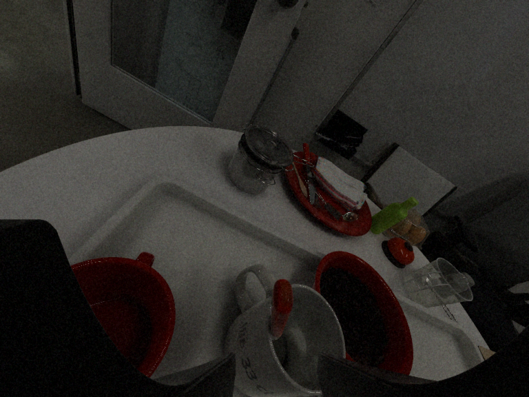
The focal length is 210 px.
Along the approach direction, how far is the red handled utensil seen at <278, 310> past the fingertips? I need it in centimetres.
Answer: 1.1 centimetres ahead.
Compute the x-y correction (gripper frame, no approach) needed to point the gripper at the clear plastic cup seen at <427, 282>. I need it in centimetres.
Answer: Go 29.2 centimetres to the right and 13.1 centimetres down.
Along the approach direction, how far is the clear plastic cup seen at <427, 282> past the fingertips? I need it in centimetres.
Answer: 26.6 centimetres ahead.
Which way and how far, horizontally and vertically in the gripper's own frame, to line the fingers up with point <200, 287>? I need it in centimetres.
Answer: Aligning the claw with point <200, 287> in the tool frame takes 8.3 centimetres to the left and 5.8 centimetres down.
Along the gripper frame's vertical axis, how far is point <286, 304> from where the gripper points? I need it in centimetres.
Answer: For the arm to point straight at point <286, 304>, its up/down shift in the end effector's frame is 2.4 centimetres up.
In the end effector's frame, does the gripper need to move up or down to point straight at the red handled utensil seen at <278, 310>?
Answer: Go up.
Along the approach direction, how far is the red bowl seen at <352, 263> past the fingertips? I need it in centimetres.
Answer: 23.2 centimetres ahead.
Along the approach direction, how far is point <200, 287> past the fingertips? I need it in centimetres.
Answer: 14.3 centimetres ahead.
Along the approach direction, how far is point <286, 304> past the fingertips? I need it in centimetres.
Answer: 1.0 centimetres ahead.
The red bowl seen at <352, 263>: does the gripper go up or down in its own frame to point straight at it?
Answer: The gripper should go down.
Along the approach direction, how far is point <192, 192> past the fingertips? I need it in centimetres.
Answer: 21.9 centimetres ahead.
